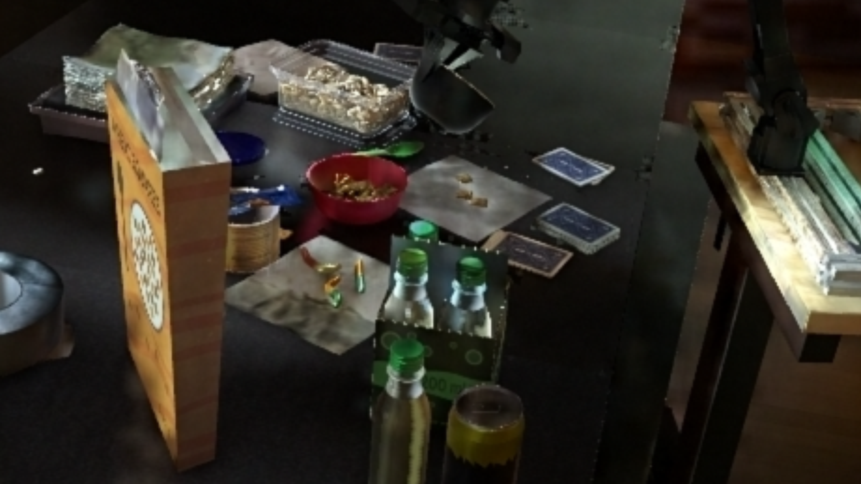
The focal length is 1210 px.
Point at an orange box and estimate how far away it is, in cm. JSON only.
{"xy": [191, 182], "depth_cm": 91.8}
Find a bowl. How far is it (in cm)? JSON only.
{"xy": [434, 101], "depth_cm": 147.7}
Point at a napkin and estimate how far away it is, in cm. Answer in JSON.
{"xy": [290, 279], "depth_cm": 132.5}
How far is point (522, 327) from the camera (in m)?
1.293
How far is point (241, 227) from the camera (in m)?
1.298
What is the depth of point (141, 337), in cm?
111.6
